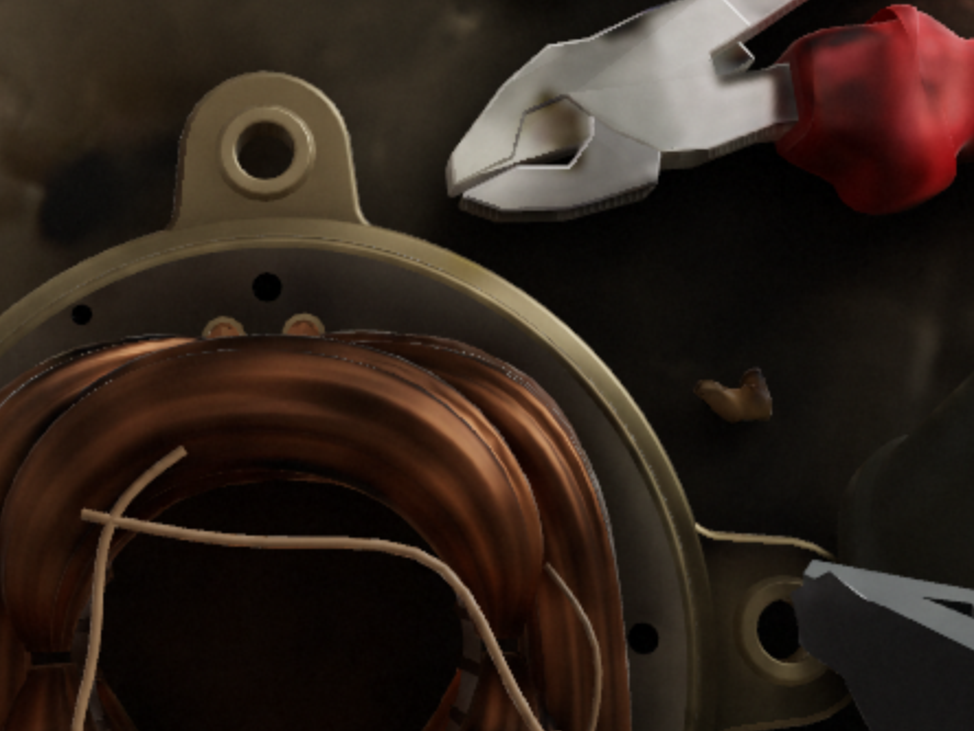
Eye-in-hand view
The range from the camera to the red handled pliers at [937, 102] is 21.1 centimeters.
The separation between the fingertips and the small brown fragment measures 11.6 centimeters.
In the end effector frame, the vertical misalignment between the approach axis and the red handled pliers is 3.0 centimeters up.
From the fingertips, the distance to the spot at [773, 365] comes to 12.4 centimeters.
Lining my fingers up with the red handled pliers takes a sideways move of 8.8 centimeters to the right.
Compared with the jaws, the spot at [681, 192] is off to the right.
